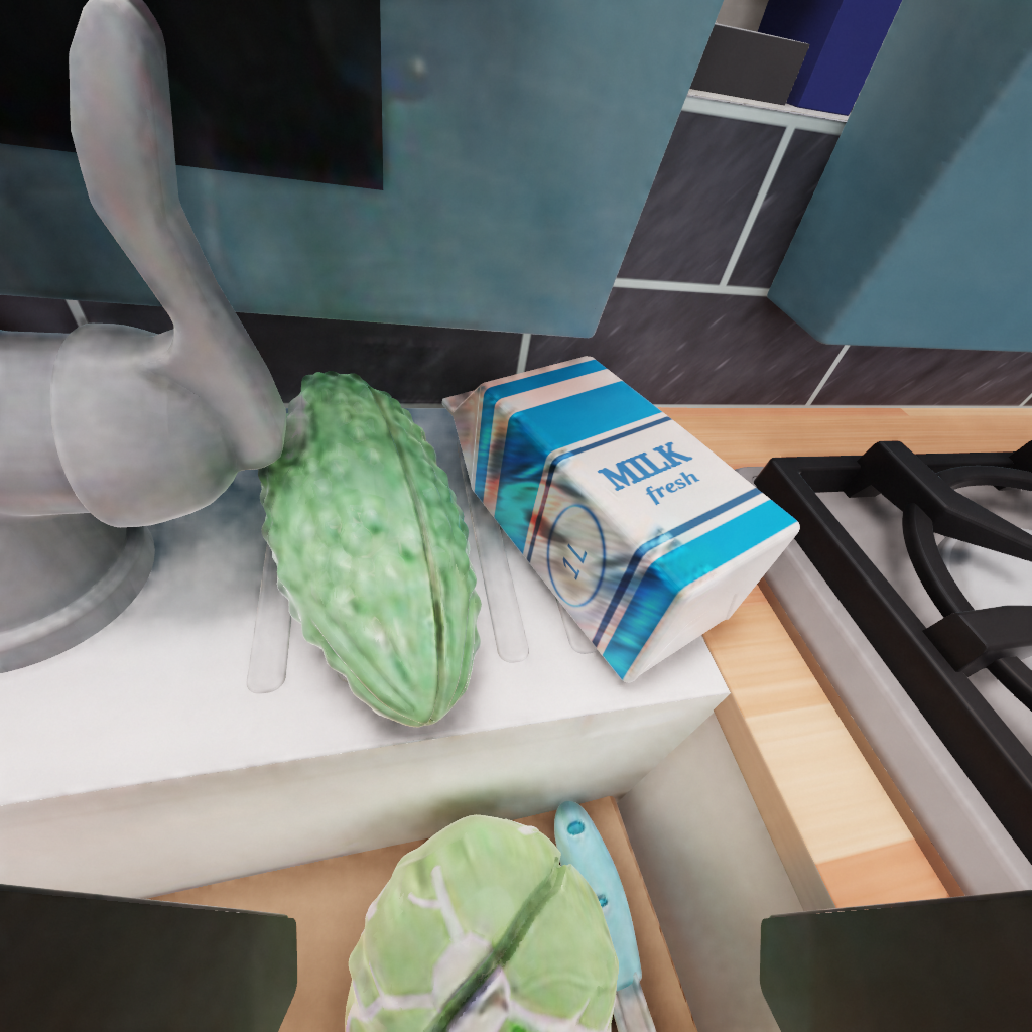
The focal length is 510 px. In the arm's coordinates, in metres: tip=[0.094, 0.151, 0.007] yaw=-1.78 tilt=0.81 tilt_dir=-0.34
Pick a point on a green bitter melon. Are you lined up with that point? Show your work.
Green bitter melon: at (373, 590)
Going straight down, the gripper lands at: (503, 960)
Gap right in the picture ≈ -0.032 m
Gap up in the picture ≈ 0.046 m
Picture right, in the arm's axes = (cos(yaw), sin(yaw)) = (cos(-1.78), sin(-1.78)) = (-0.208, -0.978)
Picture up, in the arm's axes = (-sin(yaw), cos(yaw)) = (0.978, -0.208)
Move = gap right · picture right + gap up · picture up = -0.032 · (-0.208, -0.978) + 0.046 · (0.978, -0.208) = (0.052, 0.022) m
Target = tip + move = (0.094, 0.151) + (0.052, 0.022) = (0.146, 0.173) m
Length of the move = √(0.052² + 0.022²) = 0.056 m
Lined up (within 0.02 m)? 0.056 ≥ 0.02, so no
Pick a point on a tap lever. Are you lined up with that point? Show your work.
Tap lever: at (122, 461)
Going straight down, the gripper lands at: (503, 960)
Gap right in the picture ≈ -0.073 m
Gap up in the picture ≈ 0.057 m
Picture right, in the arm's axes = (cos(yaw), sin(yaw)) = (cos(-1.78), sin(-1.78)) = (-0.208, -0.978)
Picture up, in the arm's axes = (-sin(yaw), cos(yaw)) = (0.978, -0.208)
Move = gap right · picture right + gap up · picture up = -0.073 · (-0.208, -0.978) + 0.057 · (0.978, -0.208) = (0.071, 0.060) m
Target = tip + move = (0.094, 0.151) + (0.071, 0.060) = (0.165, 0.211) m
Length of the move = √(0.071² + 0.060²) = 0.093 m
Lined up (within 0.02 m)? 0.093 ≥ 0.02, so no
